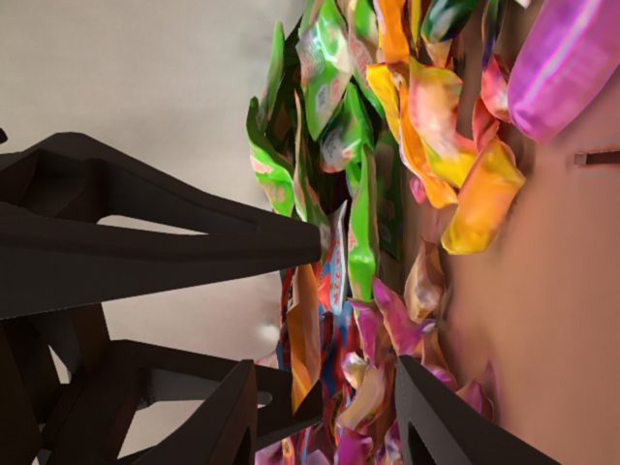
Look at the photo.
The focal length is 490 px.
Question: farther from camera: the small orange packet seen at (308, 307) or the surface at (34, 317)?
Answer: My answer is the surface at (34, 317).

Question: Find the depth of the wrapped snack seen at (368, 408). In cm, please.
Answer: Roughly 32.0 cm from the viewpoint.

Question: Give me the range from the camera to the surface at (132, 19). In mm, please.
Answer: I'd estimate 709 mm.

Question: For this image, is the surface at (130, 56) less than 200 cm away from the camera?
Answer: Yes

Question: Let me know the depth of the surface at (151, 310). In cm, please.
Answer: 81.0 cm.

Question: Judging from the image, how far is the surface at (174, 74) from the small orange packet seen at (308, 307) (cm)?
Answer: Best guess: 67.7 cm.

